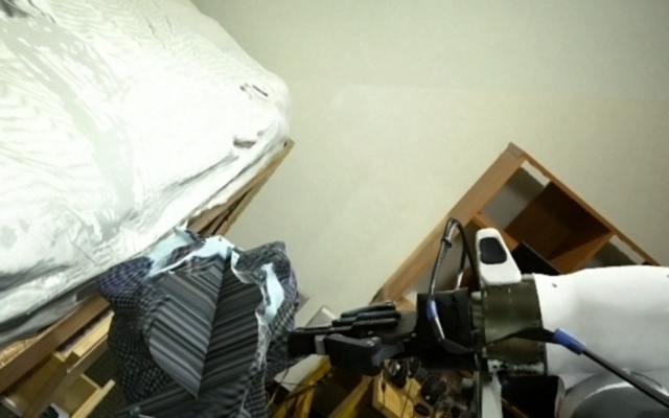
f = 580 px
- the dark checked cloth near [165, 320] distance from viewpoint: 0.49 m.
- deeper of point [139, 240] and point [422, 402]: Point [422, 402].
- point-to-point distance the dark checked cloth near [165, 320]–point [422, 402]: 1.43 m.
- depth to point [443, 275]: 2.42 m.
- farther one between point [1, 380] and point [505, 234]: Point [505, 234].
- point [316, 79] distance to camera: 2.27 m.
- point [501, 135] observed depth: 2.25 m.
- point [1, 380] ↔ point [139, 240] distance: 0.24 m.
